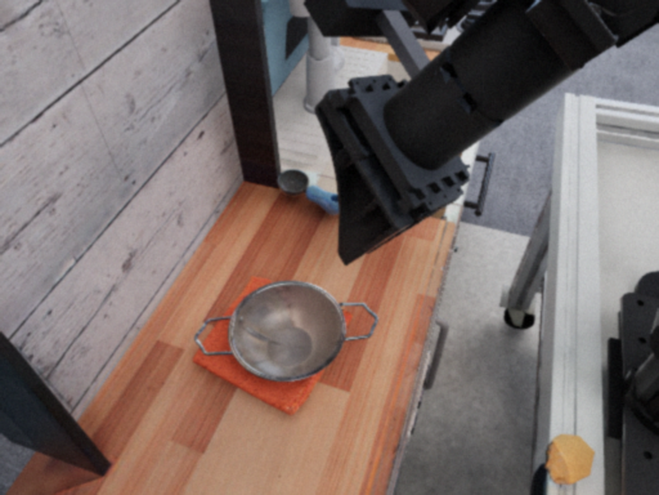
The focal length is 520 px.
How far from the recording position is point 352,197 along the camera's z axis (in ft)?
1.215

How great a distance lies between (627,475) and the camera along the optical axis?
0.365m

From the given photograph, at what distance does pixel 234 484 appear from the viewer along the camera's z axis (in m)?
0.381

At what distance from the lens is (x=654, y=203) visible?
0.625 meters

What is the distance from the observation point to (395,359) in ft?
1.461

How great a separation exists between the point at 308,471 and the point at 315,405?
0.051 metres

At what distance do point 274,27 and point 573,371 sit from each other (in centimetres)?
45.2

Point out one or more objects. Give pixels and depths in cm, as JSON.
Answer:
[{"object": "silver metal container", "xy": [267, 334], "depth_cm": 45.5}]

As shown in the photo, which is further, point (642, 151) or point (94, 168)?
point (642, 151)

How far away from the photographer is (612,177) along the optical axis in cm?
65.7

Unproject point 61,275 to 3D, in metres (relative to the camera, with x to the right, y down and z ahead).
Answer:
(-0.186, 0.019, 0.359)

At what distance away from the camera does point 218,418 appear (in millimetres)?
414

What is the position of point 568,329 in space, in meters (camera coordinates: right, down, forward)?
(0.215, 0.073, 0.466)

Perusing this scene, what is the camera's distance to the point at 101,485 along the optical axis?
0.382m

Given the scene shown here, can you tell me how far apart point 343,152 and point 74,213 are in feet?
0.620

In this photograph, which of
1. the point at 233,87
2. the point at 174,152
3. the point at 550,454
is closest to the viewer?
the point at 550,454

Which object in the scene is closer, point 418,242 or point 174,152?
point 174,152

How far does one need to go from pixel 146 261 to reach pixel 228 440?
6.60 inches
